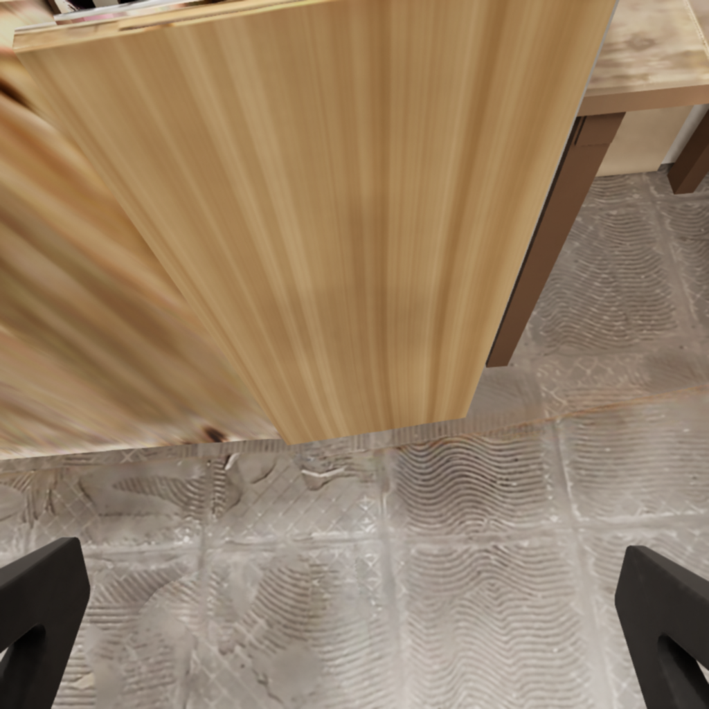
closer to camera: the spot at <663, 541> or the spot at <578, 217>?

The spot at <663, 541>

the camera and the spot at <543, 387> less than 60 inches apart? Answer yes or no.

Yes

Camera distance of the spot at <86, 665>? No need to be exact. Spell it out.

Forty-two inches

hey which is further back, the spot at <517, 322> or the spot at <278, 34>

The spot at <517, 322>

